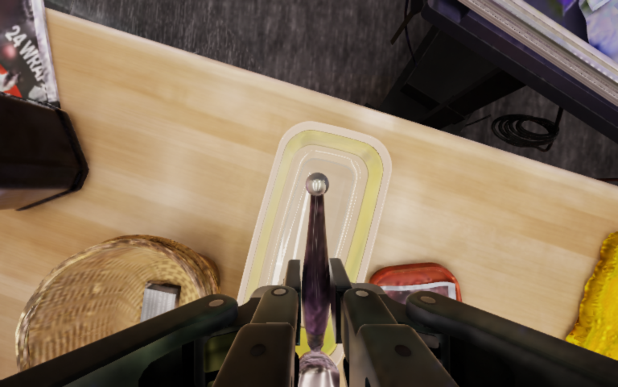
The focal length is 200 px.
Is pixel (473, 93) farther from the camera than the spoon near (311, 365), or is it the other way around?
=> pixel (473, 93)
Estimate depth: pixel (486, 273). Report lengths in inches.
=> 10.2 inches
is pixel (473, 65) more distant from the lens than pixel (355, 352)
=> yes
